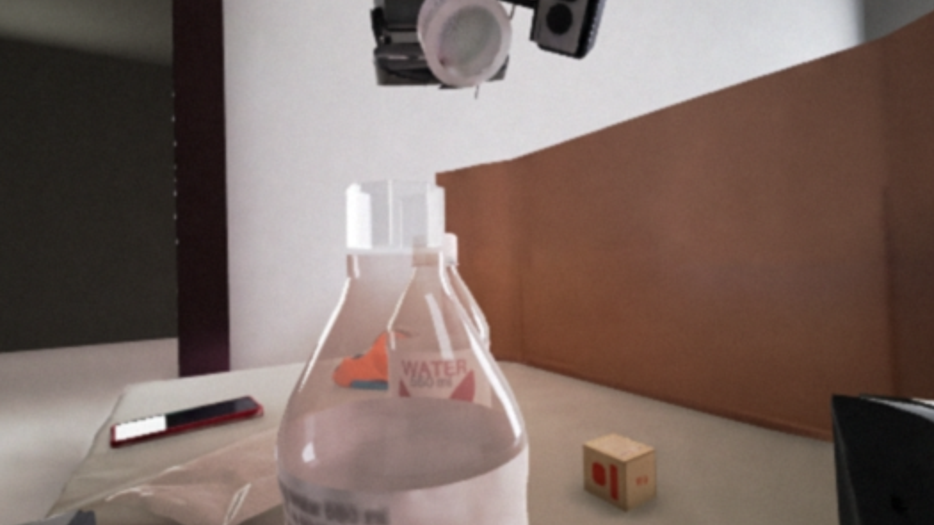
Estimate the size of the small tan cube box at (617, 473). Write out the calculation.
Physical span ≈ 6.1 cm
Edges: (583, 473), (656, 473)
Apparent span = 656 − 583 = 73 px
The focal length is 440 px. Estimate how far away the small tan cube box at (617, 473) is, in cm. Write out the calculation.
Depth = focal length × physical span / apparent span = 440 × 6.1 / 73 = 36.8 cm
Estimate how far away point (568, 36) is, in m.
0.270
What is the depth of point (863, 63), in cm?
45.1
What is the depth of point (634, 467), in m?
0.370
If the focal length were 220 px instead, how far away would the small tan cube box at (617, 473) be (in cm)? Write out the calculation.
Depth = focal length × physical span / apparent span = 220 × 6.1 / 73 = 18.4 cm
